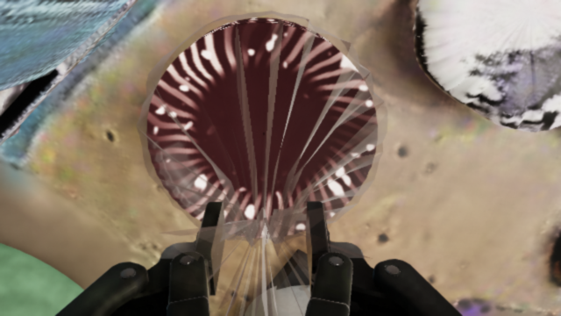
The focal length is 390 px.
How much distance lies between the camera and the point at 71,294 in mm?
468

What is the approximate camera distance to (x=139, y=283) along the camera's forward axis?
4.82 inches

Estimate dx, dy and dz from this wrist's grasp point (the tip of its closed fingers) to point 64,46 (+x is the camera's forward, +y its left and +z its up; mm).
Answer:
(100, 149, 109)

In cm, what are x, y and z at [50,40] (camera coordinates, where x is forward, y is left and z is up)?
(24.6, 14.7, 7.5)

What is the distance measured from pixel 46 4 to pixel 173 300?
0.167 metres

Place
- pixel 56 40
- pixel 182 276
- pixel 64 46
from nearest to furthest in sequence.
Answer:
pixel 182 276
pixel 56 40
pixel 64 46

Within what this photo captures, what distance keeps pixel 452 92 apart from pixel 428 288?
0.891ft

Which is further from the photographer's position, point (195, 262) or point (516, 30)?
point (516, 30)

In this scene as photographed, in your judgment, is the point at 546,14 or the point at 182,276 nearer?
the point at 182,276

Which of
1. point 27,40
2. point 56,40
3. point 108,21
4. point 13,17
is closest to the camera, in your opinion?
point 13,17

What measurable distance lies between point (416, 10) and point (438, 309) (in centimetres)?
28.0

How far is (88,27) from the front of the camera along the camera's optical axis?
28.2cm

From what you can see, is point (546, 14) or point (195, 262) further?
point (546, 14)

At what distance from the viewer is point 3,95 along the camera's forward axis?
1.091ft

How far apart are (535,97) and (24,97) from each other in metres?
0.435

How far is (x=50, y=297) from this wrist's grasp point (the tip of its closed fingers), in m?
0.391

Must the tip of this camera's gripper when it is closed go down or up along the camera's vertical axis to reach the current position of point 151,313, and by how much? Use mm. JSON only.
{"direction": "down", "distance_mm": 23}

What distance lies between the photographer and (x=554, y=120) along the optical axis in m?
0.342

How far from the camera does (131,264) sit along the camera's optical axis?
129mm

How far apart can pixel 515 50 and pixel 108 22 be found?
1.082 feet

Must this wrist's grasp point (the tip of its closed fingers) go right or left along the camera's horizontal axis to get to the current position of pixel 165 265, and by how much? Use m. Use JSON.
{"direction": "left", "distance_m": 0.034}

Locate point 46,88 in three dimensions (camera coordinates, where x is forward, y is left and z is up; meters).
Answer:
(0.323, 0.196, 0.058)

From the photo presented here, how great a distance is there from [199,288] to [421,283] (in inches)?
2.72

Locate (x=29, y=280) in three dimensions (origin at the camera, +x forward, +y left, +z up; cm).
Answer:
(43.9, 28.6, -13.9)

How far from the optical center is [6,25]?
18.2cm

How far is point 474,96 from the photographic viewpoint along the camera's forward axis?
340mm

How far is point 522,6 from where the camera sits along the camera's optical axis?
30.3 centimetres
